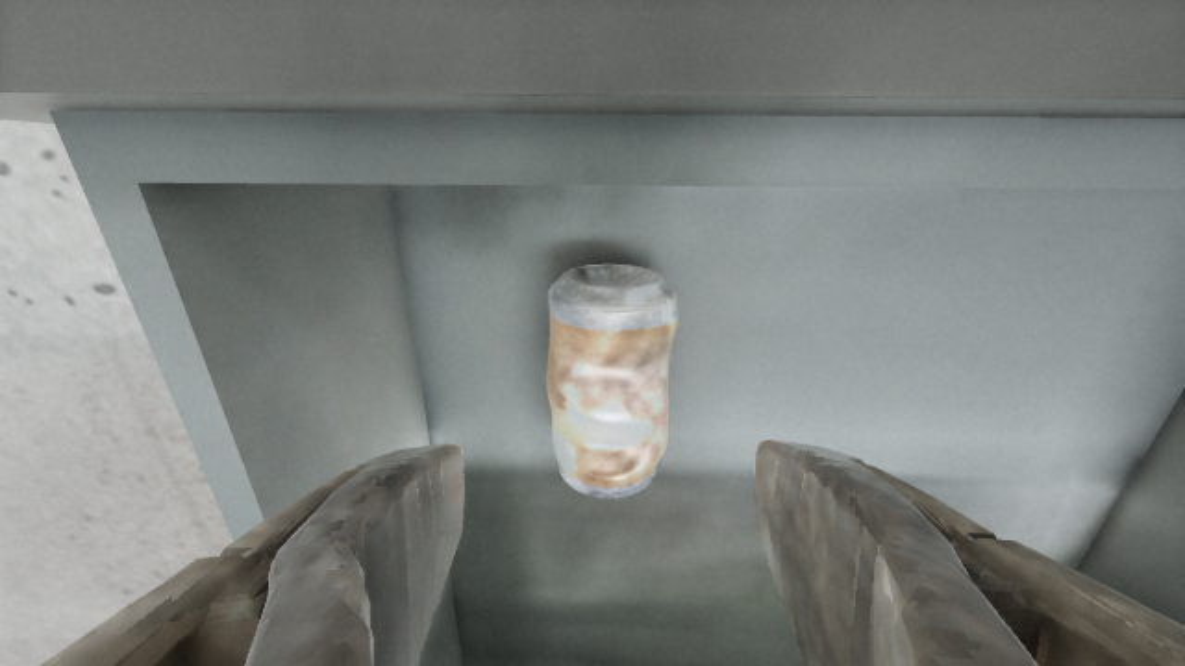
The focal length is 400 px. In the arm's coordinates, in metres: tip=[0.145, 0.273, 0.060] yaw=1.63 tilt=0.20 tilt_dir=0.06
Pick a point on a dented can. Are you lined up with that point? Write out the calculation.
Dented can: at (604, 306)
Where the gripper would land: (600, 337)
Gap right in the picture: about 0.002 m
Gap up in the picture: about 0.014 m
Picture right, in the arm's axes = (cos(yaw), sin(yaw)) = (cos(1.63), sin(1.63)) = (-0.059, 0.998)
Picture up, in the arm's axes = (-sin(yaw), cos(yaw)) = (-0.998, -0.059)
Move = gap right * picture right + gap up * picture up = 0.002 * (-0.059, 0.998) + 0.014 * (-0.998, -0.059) = (-0.014, 0.001) m
Goal = tip + move = (0.145, 0.273) + (-0.014, 0.001) = (0.131, 0.274) m
Length of the move = sqrt((-0.014)^2 + 0.001^2) = 0.014 m
Lined up (within 0.02 m)? 0.014 < 0.02, so yes
